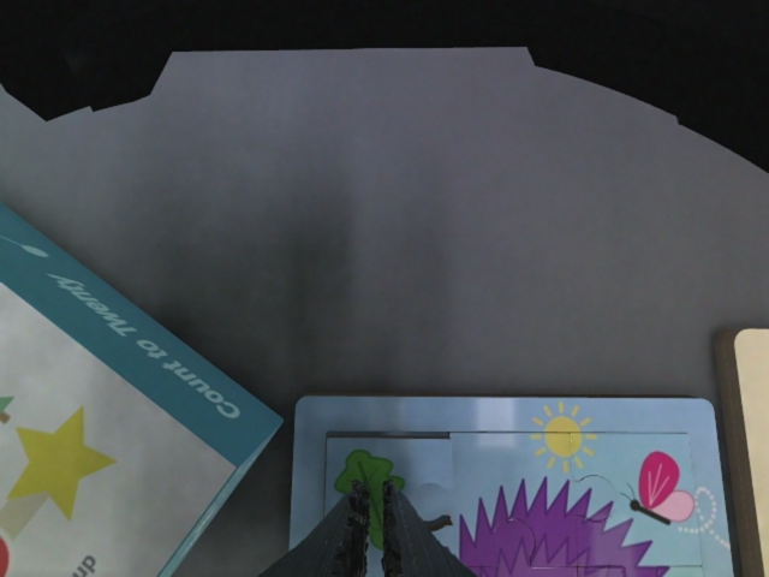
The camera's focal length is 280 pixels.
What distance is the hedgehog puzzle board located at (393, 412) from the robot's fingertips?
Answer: roughly 26 millimetres
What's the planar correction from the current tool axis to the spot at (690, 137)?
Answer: right 126 millimetres, up 123 millimetres
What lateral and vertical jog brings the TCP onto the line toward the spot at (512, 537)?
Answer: right 44 millimetres, down 18 millimetres
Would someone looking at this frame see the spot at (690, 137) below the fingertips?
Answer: no
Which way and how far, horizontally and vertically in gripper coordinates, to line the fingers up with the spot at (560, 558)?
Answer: right 59 millimetres, down 24 millimetres
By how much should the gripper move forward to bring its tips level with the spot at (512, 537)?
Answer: roughly 10 millimetres
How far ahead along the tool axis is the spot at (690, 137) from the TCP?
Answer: roughly 36 millimetres
